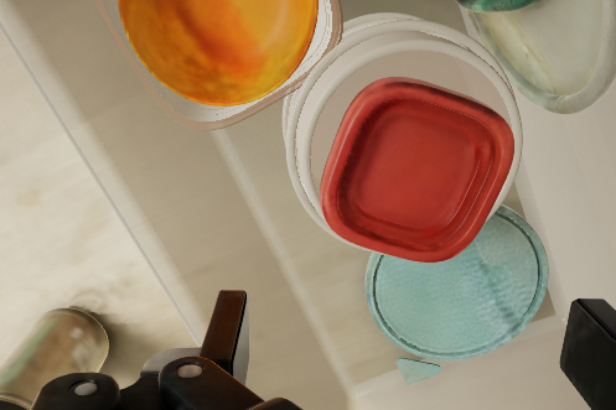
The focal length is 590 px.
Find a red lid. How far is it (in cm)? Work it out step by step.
Position in the image: (378, 181)
Edge pixels: (388, 255), (444, 88)
Size in pixels = √((444 − 388)² + (255 − 88)²) = 176 px
True size ≈ 6.5 cm
Distance from the camera = focal length × true size ÷ size in pixels = 590 × 6.5 ÷ 176 = 21.8 cm
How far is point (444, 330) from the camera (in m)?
0.346
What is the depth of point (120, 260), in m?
0.346
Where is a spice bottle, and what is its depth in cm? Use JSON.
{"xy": [32, 369], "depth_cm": 30.1}
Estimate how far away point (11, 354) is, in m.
0.316
